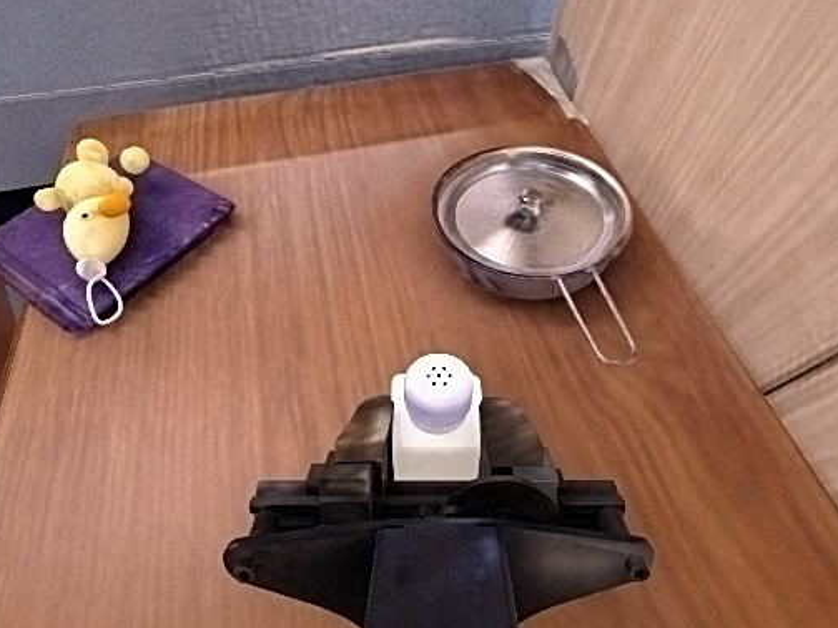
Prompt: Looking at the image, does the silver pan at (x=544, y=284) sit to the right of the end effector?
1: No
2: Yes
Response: 2

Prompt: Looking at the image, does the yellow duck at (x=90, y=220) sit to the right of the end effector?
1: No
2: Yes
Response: 1

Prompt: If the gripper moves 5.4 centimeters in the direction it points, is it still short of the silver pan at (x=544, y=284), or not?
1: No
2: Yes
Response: 2

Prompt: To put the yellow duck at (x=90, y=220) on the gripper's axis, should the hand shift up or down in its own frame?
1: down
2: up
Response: 2

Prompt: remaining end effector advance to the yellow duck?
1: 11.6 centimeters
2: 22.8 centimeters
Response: 1

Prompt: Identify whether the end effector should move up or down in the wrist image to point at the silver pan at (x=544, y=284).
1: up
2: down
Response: 1

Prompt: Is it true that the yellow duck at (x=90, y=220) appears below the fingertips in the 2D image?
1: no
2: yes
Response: 1

